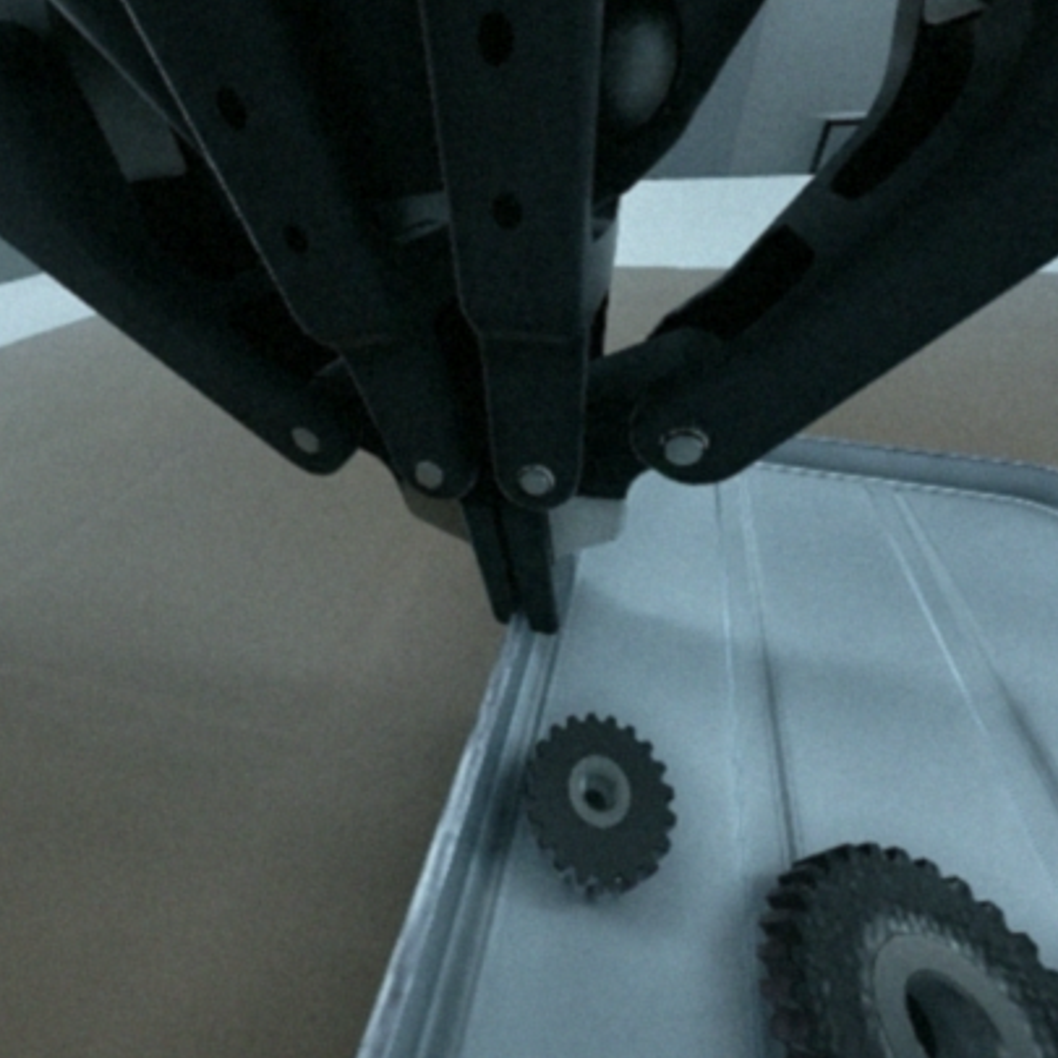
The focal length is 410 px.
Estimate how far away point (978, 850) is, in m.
0.063
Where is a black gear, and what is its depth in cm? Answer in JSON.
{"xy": [1025, 1054], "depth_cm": 4.3}
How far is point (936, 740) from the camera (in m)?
0.074
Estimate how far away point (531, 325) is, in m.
0.039
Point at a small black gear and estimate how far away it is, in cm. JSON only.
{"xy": [609, 860], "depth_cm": 5.6}
